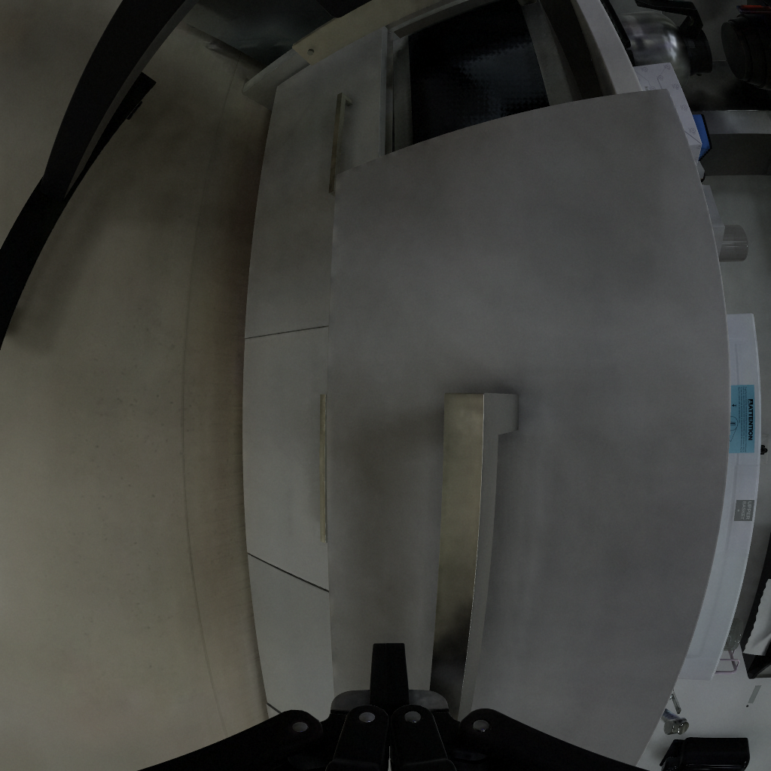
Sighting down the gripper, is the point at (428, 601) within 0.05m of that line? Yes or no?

Yes.

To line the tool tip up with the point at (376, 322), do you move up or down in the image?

Up.

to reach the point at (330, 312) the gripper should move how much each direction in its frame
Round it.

0.03m left, 0.14m up, 0.05m forward.

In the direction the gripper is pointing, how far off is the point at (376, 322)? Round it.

0.03m.

